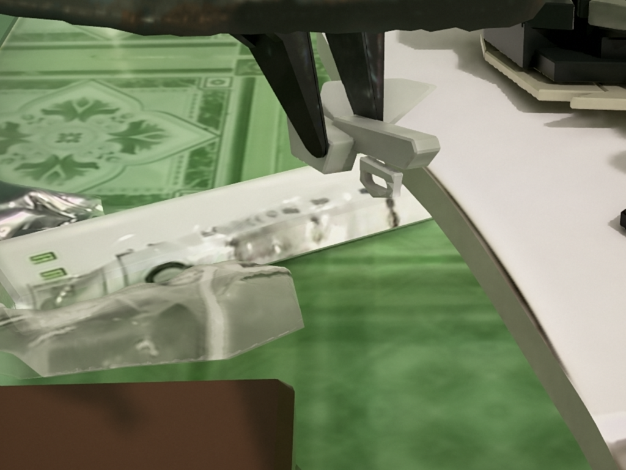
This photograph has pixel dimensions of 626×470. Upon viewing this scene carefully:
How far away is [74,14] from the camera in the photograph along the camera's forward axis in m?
0.123

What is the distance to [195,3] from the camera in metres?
0.124

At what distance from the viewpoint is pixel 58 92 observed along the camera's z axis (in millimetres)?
1124

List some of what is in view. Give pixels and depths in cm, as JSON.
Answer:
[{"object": "clear plastic bag", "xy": [241, 307], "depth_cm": 78.4}]

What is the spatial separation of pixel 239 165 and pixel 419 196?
0.614m

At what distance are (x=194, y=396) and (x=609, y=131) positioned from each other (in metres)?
0.160

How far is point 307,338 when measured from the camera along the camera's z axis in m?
0.798

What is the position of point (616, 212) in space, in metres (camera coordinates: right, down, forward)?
(0.075, -0.006, 0.355)

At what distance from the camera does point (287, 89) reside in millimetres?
330

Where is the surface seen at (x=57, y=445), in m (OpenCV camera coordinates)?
(-0.079, 0.065, 0.445)

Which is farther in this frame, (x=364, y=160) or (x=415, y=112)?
(x=415, y=112)

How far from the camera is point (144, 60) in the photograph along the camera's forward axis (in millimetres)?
1177

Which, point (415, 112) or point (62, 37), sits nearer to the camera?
point (415, 112)

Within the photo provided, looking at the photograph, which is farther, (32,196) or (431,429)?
(32,196)

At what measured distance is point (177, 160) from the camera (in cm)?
100.7

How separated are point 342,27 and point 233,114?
0.952m

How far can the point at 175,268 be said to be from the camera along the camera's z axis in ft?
2.744
